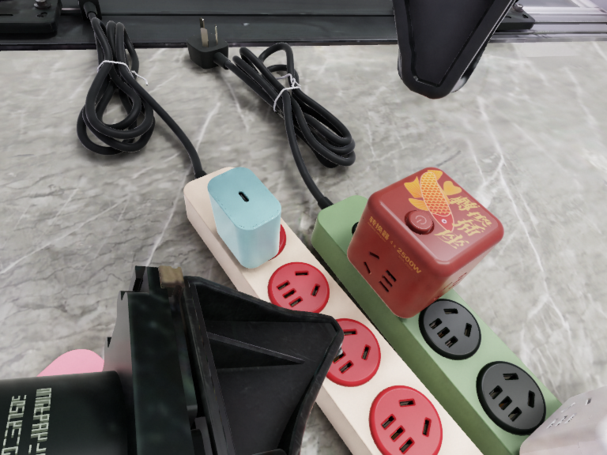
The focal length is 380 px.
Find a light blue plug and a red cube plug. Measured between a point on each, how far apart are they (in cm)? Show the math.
Light blue plug: at (258, 223), depth ≈ 19.3 cm
Red cube plug: at (433, 224), depth ≈ 18.8 cm
Gap in the image plane ≈ 8.8 cm
Depth gap = 19.3 − 18.8 = 0.5 cm
Straight-line distance = √(gap in the image plane² + depth gap²) = √(8.8² + 0.5²) = 8.8 cm
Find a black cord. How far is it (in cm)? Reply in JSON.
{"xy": [231, 65], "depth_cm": 37.4}
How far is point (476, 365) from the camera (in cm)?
21.1
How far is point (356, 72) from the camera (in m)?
0.433
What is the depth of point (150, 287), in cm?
10.3
